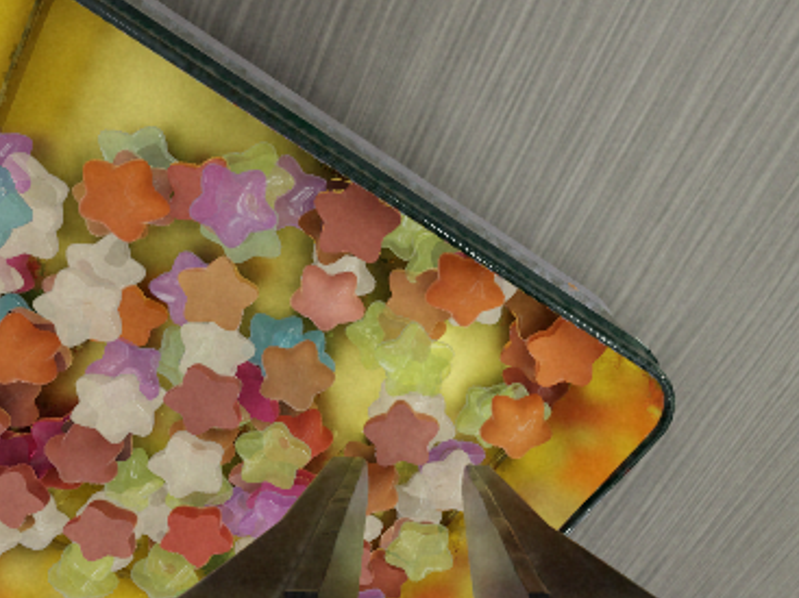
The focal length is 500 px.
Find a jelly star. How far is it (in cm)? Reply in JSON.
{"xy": [408, 438], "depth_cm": 13.6}
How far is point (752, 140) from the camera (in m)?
0.134
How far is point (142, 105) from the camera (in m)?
0.125
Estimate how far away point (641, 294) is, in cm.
14.7
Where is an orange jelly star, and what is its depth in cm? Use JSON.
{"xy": [504, 427], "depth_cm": 13.7}
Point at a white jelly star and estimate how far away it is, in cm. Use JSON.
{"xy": [70, 307], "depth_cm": 12.2}
